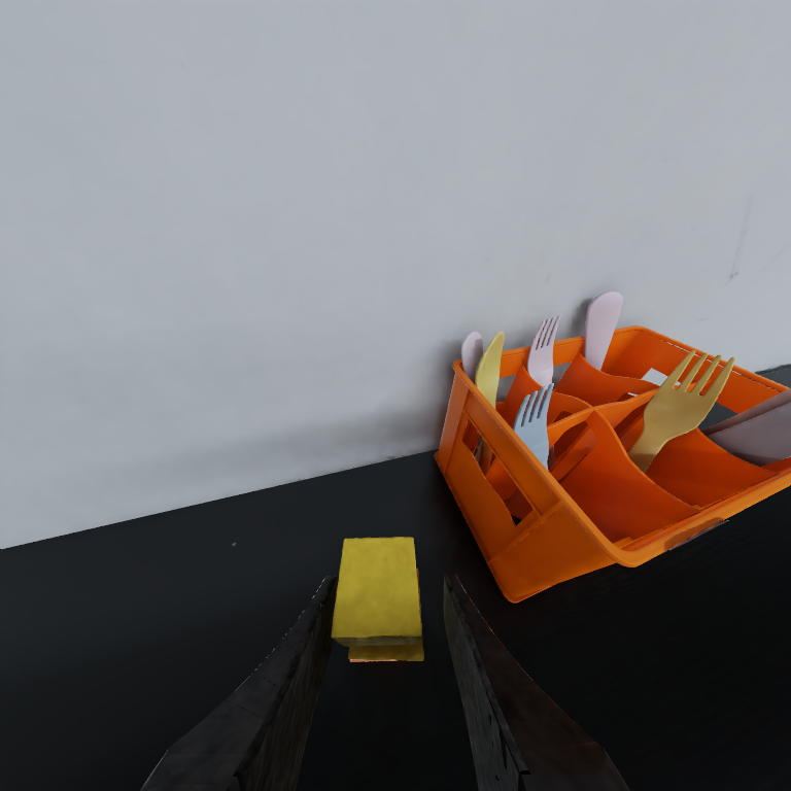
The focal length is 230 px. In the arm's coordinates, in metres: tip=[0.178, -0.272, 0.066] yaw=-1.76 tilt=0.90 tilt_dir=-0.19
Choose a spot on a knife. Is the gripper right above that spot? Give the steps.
Knife: pixel (768, 435)
Spot straight below the gripper: (390, 594)
Error right in the picture ≈ 0.197 m
Error up in the picture ≈ 0.056 m
Picture right, in the arm's axes = (cos(yaw), sin(yaw)) = (cos(-1.76), sin(-1.76)) = (-0.188, -0.982)
Picture up, in the arm's axes = (-sin(yaw), cos(yaw)) = (0.982, -0.188)
Move = error right · picture right + error up · picture up = 0.197 · (-0.188, -0.982) + 0.056 · (0.982, -0.188) = (0.018, -0.204) m
Goal = tip + move = (0.178, -0.272) + (0.018, -0.204) = (0.196, -0.476) m
Distance to move = √(0.018² + (-0.204)²) = 0.205 m
Lined up (within 0.02 m)? 0.205 ≥ 0.02, so no
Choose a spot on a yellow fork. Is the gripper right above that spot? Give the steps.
Yellow fork: pixel (660, 420)
Spot straight below the gripper: (390, 594)
Error right in the picture ≈ 0.182 m
Error up in the picture ≈ 0.086 m
Picture right, in the arm's axes = (cos(yaw), sin(yaw)) = (cos(-1.76), sin(-1.76)) = (-0.188, -0.982)
Picture up, in the arm's axes = (-sin(yaw), cos(yaw)) = (0.982, -0.188)
Move = error right · picture right + error up · picture up = 0.182 · (-0.188, -0.982) + 0.086 · (0.982, -0.188) = (0.050, -0.195) m
Goal = tip + move = (0.178, -0.272) + (0.050, -0.195) = (0.228, -0.467) m
Distance to move = √(0.050² + (-0.195)²) = 0.201 m
Lined up (within 0.02 m)? 0.201 ≥ 0.02, so no
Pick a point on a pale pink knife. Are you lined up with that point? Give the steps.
Pale pink knife: pixel (595, 351)
Spot straight below the gripper: (390, 594)
Error right in the picture ≈ 0.175 m
Error up in the picture ≈ 0.154 m
Picture right, in the arm's axes = (cos(yaw), sin(yaw)) = (cos(-1.76), sin(-1.76)) = (-0.188, -0.982)
Picture up, in the arm's axes = (-sin(yaw), cos(yaw)) = (0.982, -0.188)
Move = error right · picture right + error up · picture up = 0.175 · (-0.188, -0.982) + 0.154 · (0.982, -0.188) = (0.118, -0.201) m
Goal = tip + move = (0.178, -0.272) + (0.118, -0.201) = (0.296, -0.473) m
Distance to move = √(0.118² + (-0.201)²) = 0.233 m
Lined up (within 0.02 m)? 0.233 ≥ 0.02, so no
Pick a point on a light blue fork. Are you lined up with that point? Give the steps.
Light blue fork: pixel (527, 432)
Spot straight below the gripper: (390, 594)
Error right in the picture ≈ 0.080 m
Error up in the picture ≈ 0.067 m
Picture right, in the arm's axes = (cos(yaw), sin(yaw)) = (cos(-1.76), sin(-1.76)) = (-0.188, -0.982)
Picture up, in the arm's axes = (-sin(yaw), cos(yaw)) = (0.982, -0.188)
Move = error right · picture right + error up · picture up = 0.080 · (-0.188, -0.982) + 0.067 · (0.982, -0.188) = (0.051, -0.091) m
Goal = tip + move = (0.178, -0.272) + (0.051, -0.091) = (0.229, -0.363) m
Distance to move = √(0.051² + (-0.091)²) = 0.104 m
Lined up (within 0.02 m)? 0.104 ≥ 0.02, so no
